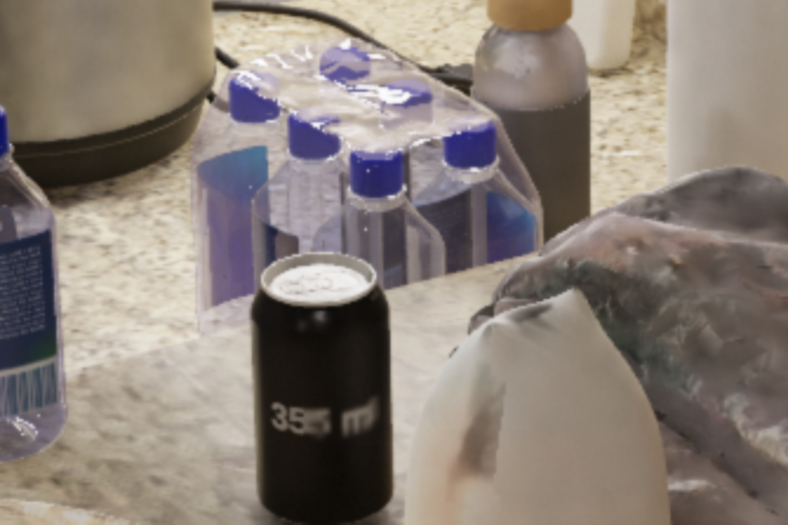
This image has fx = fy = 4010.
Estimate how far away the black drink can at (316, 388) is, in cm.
191.7
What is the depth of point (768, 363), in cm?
194.0
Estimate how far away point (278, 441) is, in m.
1.90
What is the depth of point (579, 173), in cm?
229.2
